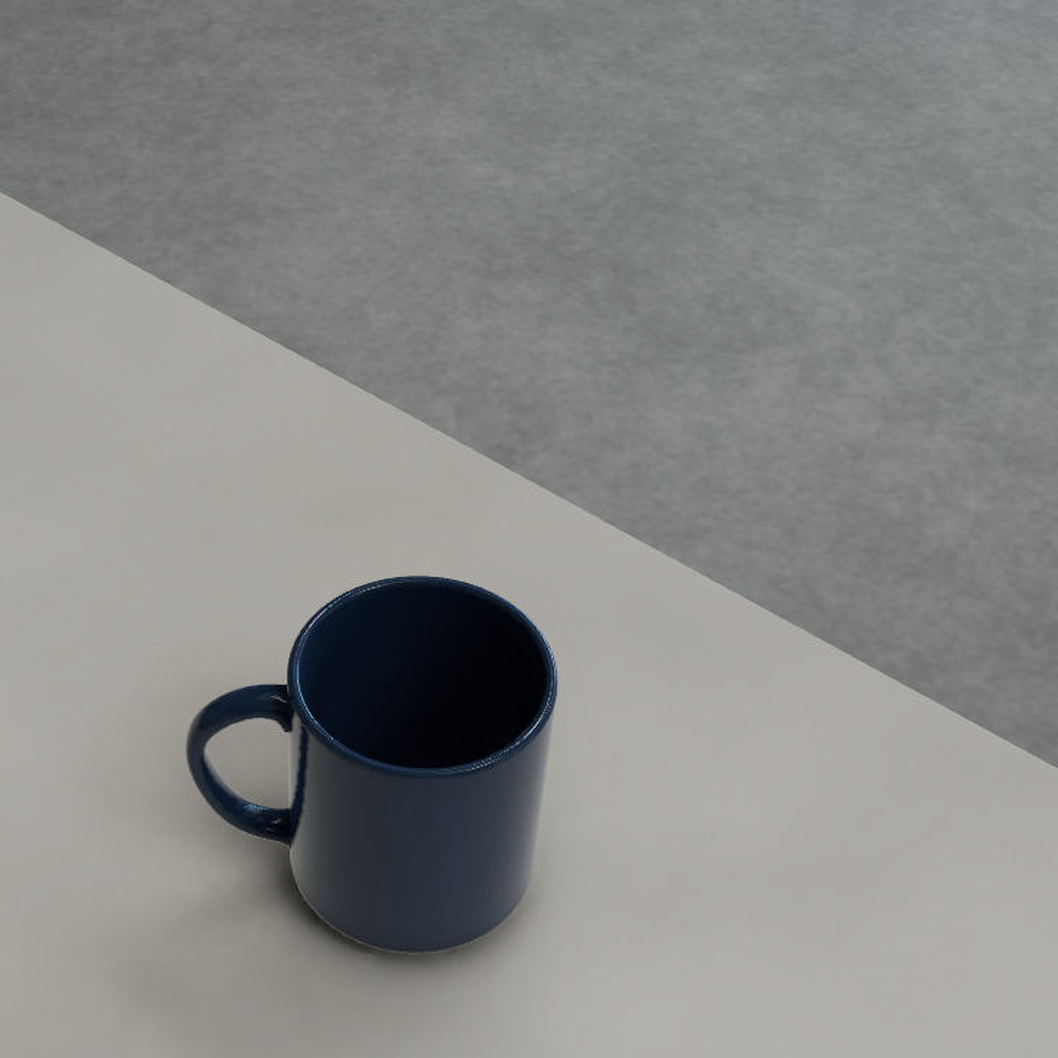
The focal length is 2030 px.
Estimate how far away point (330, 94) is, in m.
2.256
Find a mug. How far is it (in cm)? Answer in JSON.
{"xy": [395, 784], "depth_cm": 57.8}
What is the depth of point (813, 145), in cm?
219.2
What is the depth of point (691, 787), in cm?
69.3
